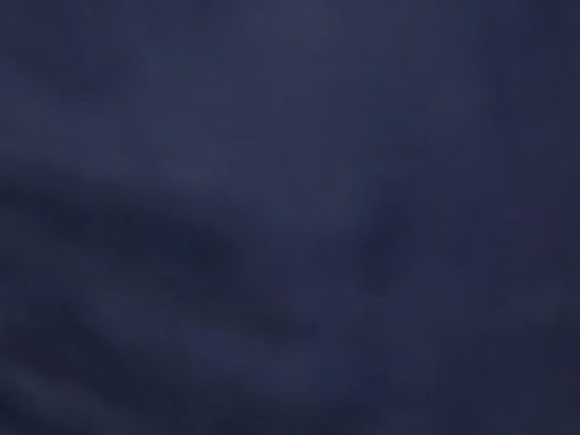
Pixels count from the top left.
What's the camera's distance to the surface at (x=214, y=268) (cm)? A rough figure will do.
Answer: Depth: 11 centimetres.
Estimate the camera's range to the surface at (x=360, y=5). Answer in cm. A rough figure will do.
Answer: Maybe 9 centimetres.
Which is the more distant of the surface at (x=271, y=220) and the surface at (x=97, y=370)?
Answer: That's the surface at (x=97, y=370).
does the surface at (x=129, y=347) sit further than 20 centimetres away from the lens
(Y/N)
Answer: N
What's the depth to the surface at (x=14, y=34) (cm)? A rough figure will do.
Answer: Maybe 10 centimetres.
How far back from the lens is the surface at (x=483, y=352) (cm)? A rough figure will do.
Answer: About 11 centimetres from the camera.
